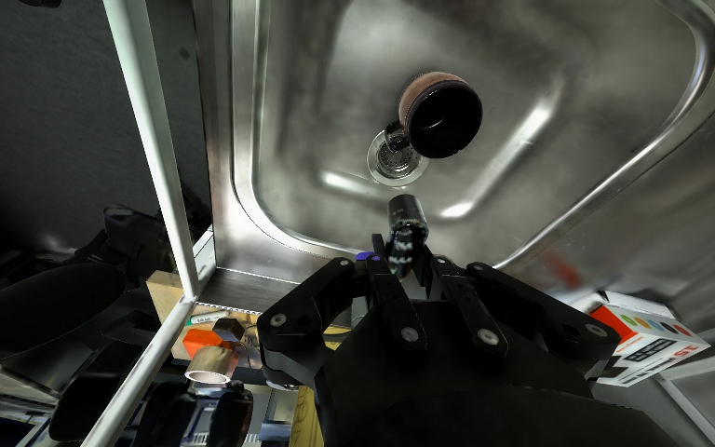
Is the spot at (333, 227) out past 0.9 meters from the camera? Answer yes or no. No.
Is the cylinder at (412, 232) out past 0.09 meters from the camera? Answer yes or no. Yes.
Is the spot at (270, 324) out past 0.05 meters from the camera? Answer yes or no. Yes.
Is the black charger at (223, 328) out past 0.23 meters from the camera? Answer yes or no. Yes.
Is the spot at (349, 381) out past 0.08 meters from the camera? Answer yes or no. No.
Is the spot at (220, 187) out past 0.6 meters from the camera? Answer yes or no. No.
